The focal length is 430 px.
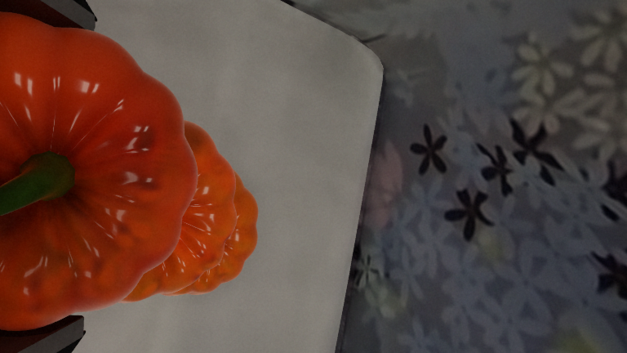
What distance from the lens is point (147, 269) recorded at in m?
0.127

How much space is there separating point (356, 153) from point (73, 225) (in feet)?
0.973

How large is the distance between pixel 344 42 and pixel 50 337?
12.52 inches

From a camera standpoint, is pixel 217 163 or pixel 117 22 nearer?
pixel 217 163

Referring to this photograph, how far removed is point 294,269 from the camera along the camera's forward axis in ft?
1.143

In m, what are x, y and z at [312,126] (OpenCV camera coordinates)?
(-0.001, -0.041, 0.358)

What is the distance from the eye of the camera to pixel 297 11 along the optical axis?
0.349 meters

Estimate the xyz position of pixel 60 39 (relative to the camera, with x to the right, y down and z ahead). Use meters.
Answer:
(-0.063, -0.034, 0.107)

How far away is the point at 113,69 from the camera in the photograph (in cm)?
10.9

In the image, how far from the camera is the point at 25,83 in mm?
98

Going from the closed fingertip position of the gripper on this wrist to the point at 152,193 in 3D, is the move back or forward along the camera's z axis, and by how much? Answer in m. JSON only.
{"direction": "back", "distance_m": 0.039}

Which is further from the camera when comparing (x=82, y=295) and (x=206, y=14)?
(x=206, y=14)

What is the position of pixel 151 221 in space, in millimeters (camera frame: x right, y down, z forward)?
(-44, 12, 117)

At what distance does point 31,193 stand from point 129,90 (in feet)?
0.121

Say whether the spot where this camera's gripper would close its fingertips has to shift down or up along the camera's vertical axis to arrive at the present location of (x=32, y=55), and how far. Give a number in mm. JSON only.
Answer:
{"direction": "up", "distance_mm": 27}

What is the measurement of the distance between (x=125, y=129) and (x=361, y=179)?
0.291 metres

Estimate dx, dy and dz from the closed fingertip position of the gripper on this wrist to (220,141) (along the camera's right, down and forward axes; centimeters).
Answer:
(1.6, -2.5, 16.0)

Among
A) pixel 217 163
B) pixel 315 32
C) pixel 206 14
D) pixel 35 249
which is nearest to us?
pixel 35 249

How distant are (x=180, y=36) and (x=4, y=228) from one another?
229 millimetres

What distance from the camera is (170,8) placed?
29.3cm

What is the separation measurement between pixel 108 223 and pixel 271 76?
245mm

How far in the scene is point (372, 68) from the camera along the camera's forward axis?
1.293ft

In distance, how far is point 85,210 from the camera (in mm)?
108

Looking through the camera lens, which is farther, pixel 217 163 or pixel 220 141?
pixel 220 141

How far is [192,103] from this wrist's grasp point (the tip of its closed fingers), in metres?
0.157

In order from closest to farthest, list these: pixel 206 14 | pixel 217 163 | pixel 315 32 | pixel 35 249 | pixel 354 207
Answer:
pixel 35 249 → pixel 217 163 → pixel 206 14 → pixel 315 32 → pixel 354 207

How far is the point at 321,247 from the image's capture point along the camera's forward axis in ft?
1.191
